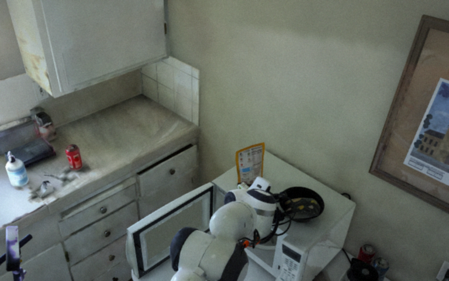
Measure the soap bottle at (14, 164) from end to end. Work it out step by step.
Physical size ≈ 17.6 cm
Edge pixels: (10, 151), (21, 186)
Size in pixels = √((21 - 10)² + (186 - 151)²) = 37 px
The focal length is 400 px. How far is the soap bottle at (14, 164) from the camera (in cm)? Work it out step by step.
Distance = focal length × physical size / size in pixels = 400 × 17.6 / 37 = 190.3 cm
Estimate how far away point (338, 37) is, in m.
1.495
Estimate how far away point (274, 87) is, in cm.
181.6
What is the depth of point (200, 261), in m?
1.025
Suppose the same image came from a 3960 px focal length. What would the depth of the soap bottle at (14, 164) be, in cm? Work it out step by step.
Distance = focal length × physical size / size in pixels = 3960 × 17.6 / 37 = 1883.7 cm
